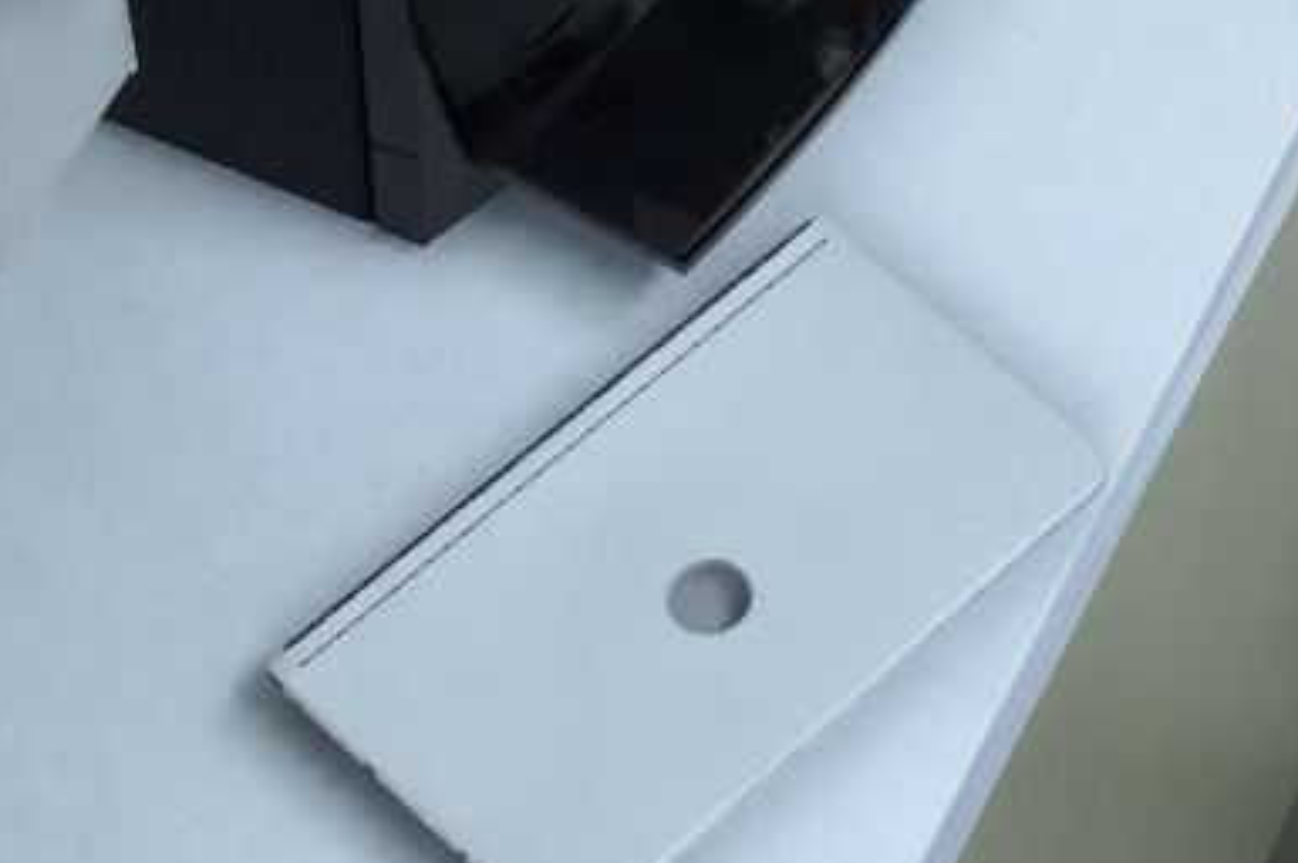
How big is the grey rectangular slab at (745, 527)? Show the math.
Actual size ≈ 17.2 cm
Opposite edges: (422, 808), (964, 339)
Size in the image = √((964 − 422)² + (808 − 339)²) = 717 px
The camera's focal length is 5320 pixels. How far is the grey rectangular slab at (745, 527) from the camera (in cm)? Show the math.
Depth = focal length × actual size ÷ size in the image = 5320 × 17.2 ÷ 717 = 127.6 cm
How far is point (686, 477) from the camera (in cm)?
122.3
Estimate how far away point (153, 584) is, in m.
1.23
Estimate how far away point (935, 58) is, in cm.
132.3
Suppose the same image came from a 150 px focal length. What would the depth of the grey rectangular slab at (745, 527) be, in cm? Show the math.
Depth = focal length × actual size ÷ size in the image = 150 × 17.2 ÷ 717 = 3.6 cm
